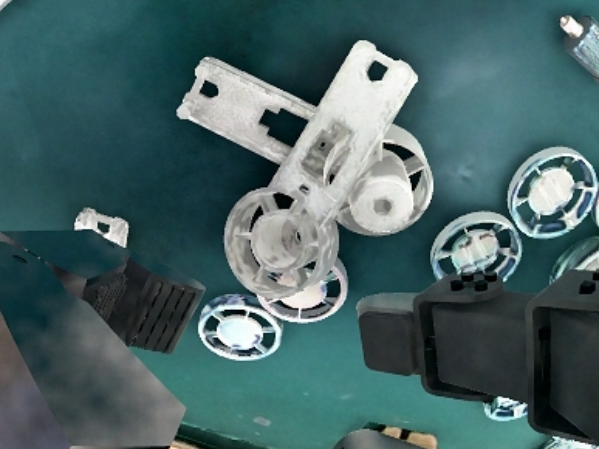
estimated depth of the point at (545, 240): 20cm
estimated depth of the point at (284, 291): 17cm
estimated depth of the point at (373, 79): 16cm
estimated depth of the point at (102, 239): 13cm
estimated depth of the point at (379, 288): 21cm
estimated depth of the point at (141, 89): 16cm
